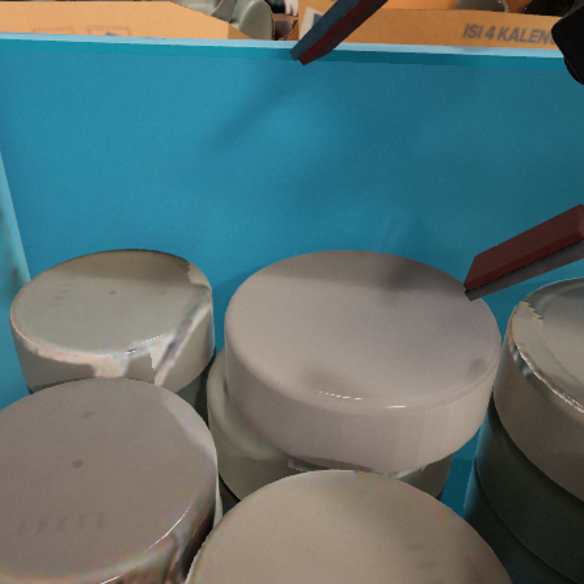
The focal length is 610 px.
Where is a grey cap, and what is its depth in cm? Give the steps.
Pixel: (368, 330)
Opposite edges: (225, 361), (498, 361)
Size in pixels = 498 − 225 = 273 px
Real size ≈ 10.6 cm
Distance = focal length × real size / size in pixels = 610 × 10.6 / 273 = 23.7 cm
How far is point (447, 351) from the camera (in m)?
0.239
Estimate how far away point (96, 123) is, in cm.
31.4
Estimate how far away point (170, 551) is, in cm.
18.6
